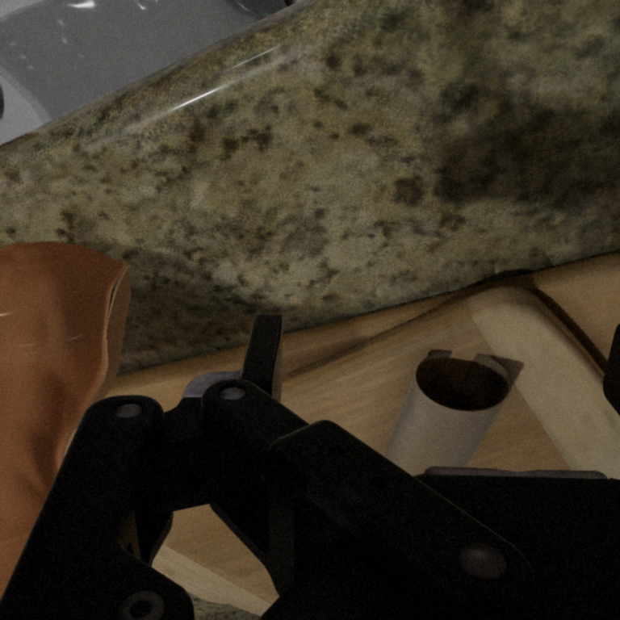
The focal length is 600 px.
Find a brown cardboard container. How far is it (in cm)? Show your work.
Position in the image: (421, 437)
Opposite edges: (407, 390), (484, 436)
Size in pixels = √((484 - 407)² + (436 - 390)²) = 90 px
True size ≈ 4.5 cm
Distance = focal length × true size / size in pixels = 600 × 4.5 / 90 = 30.0 cm
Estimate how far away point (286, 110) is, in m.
0.245
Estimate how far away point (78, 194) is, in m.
0.275
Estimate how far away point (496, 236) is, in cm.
28.8
